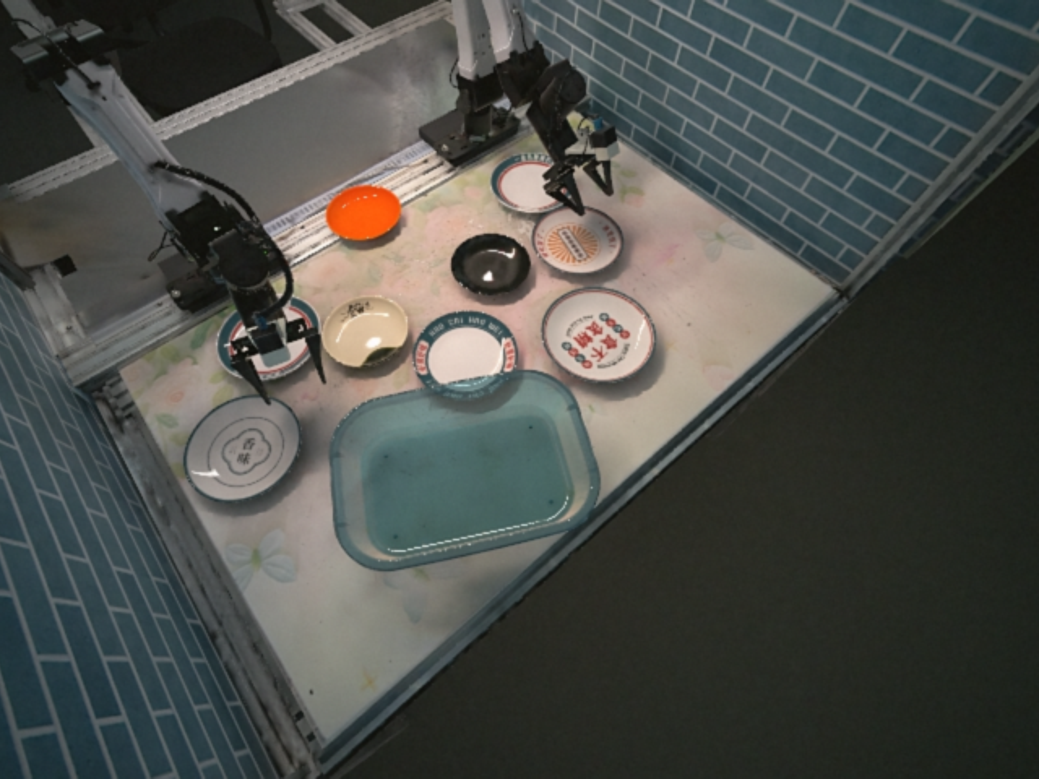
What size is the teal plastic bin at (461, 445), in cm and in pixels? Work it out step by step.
True span: about 36.7 cm
Opposite edges: (331, 494), (590, 442)
Span in the image = sqrt((590 - 331)^2 + (494 - 442)^2) = 264 px
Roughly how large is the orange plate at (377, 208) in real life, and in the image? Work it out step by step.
True span: about 15.1 cm
Opposite edges: (326, 212), (400, 212)
Span in the image = 400 - 326 = 74 px
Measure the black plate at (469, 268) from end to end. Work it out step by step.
True span: about 15.1 cm
Opposite edges: (451, 264), (530, 264)
Span in the image = 530 - 451 = 79 px
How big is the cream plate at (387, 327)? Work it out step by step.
True span: about 15.0 cm
Opposite edges: (321, 331), (407, 331)
Span in the image = 407 - 321 = 86 px
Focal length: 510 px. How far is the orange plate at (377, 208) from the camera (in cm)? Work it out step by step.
Distance from the camera = focal length * true span / span in the image = 510 * 15.1 / 74 = 104.1 cm
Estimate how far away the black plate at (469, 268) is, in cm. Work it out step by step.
Distance from the camera = focal length * true span / span in the image = 510 * 15.1 / 79 = 97.5 cm
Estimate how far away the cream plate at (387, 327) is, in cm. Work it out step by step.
Distance from the camera = focal length * true span / span in the image = 510 * 15.0 / 86 = 89.0 cm
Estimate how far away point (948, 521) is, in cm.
151.3
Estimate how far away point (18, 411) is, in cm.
65.5
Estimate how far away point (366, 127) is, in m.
1.189
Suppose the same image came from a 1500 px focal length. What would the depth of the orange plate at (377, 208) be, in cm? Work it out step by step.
Distance from the camera = focal length * true span / span in the image = 1500 * 15.1 / 74 = 306.1 cm
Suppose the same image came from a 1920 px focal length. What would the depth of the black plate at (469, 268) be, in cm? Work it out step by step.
Distance from the camera = focal length * true span / span in the image = 1920 * 15.1 / 79 = 367.0 cm
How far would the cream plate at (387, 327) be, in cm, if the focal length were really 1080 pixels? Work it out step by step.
Distance from the camera = focal length * true span / span in the image = 1080 * 15.0 / 86 = 188.4 cm
